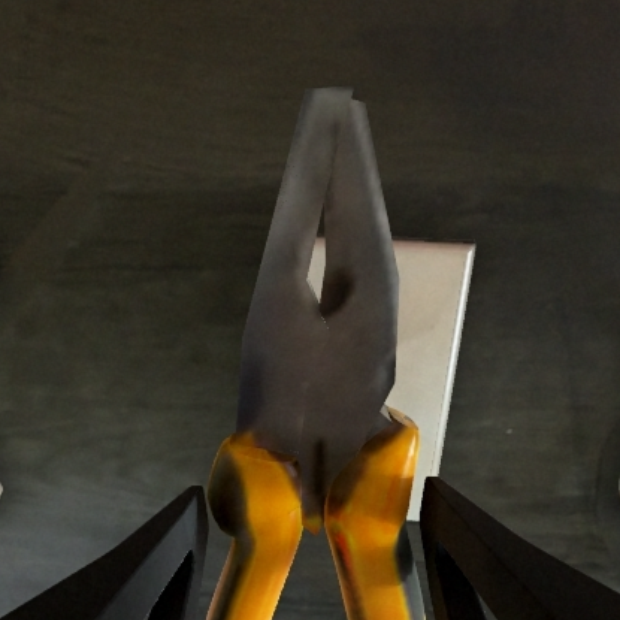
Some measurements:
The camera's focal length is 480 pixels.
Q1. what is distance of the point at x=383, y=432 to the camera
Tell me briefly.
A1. Maybe 9.6 cm.

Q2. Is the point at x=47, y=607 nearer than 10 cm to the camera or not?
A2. Yes

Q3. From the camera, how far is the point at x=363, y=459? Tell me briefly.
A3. 9.5 cm or so.

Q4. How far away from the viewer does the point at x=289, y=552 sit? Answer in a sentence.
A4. Its depth is about 9.8 cm.

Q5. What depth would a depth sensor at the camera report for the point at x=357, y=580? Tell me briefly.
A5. Close to 9.7 cm.

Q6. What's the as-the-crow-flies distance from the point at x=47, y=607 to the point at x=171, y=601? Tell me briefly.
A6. Just about 3.9 cm.

